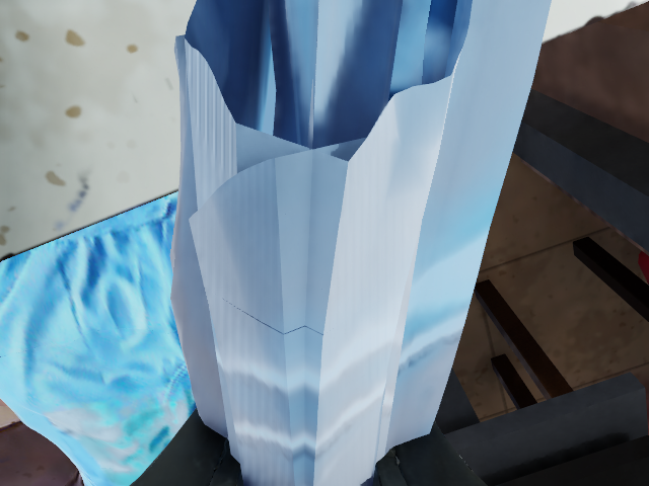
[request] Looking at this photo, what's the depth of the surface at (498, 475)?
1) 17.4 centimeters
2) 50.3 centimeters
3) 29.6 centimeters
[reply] 3) 29.6 centimeters
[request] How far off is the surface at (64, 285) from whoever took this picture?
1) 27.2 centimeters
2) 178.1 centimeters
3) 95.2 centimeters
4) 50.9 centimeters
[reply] 4) 50.9 centimeters
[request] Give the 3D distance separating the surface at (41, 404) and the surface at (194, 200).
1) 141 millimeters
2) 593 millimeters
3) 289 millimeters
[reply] 2) 593 millimeters
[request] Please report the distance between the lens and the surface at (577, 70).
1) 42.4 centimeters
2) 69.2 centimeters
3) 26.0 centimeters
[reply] 2) 69.2 centimeters
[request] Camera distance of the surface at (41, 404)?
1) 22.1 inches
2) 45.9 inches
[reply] 1) 22.1 inches
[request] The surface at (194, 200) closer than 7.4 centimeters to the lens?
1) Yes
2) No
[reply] 1) Yes
